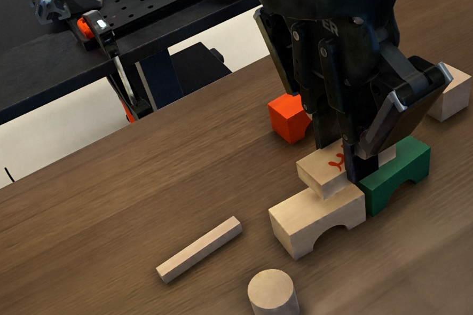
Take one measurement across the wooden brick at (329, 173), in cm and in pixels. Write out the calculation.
Actual size ≈ 3.2 cm
Edge pixels: (316, 150), (339, 190)
Apparent size = √((339 - 316)² + (190 - 150)²) = 46 px
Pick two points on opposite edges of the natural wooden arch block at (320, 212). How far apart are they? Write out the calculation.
Actual size ≈ 6.7 cm
Edge pixels: (277, 237), (360, 190)
Apparent size = √((360 - 277)² + (237 - 190)²) = 95 px
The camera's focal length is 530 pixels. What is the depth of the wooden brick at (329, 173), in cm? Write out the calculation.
Distance from the camera = focal length · actual size / apparent size = 530 · 3.2 / 46 = 36.9 cm
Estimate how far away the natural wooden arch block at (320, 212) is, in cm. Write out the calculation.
Distance from the camera = focal length · actual size / apparent size = 530 · 6.7 / 95 = 37.4 cm
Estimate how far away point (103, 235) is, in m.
0.435
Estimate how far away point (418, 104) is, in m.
0.254
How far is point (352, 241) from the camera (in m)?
0.377
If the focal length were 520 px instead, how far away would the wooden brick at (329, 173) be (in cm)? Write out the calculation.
Distance from the camera = focal length · actual size / apparent size = 520 · 3.2 / 46 = 36.2 cm
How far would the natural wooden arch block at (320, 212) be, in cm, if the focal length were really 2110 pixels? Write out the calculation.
Distance from the camera = focal length · actual size / apparent size = 2110 · 6.7 / 95 = 148.8 cm
